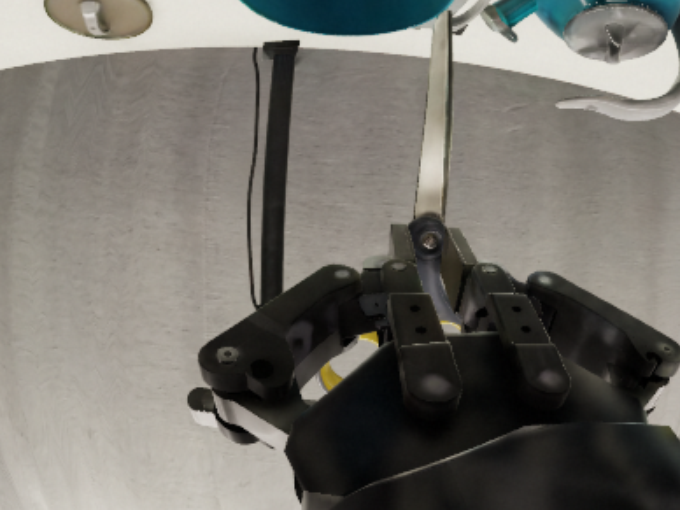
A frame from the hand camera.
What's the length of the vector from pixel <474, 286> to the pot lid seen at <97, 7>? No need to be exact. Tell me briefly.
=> The real-world distance between pixel <474, 286> and the pot lid seen at <97, 7> is approximately 37 centimeters.
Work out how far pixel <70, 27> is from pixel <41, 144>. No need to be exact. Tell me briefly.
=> The straight-line distance between pixel <70, 27> and pixel <41, 144> is 64 centimeters.
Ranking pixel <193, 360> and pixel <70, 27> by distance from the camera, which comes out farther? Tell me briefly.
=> Of pixel <193, 360> and pixel <70, 27>, the one farther from the camera is pixel <193, 360>.
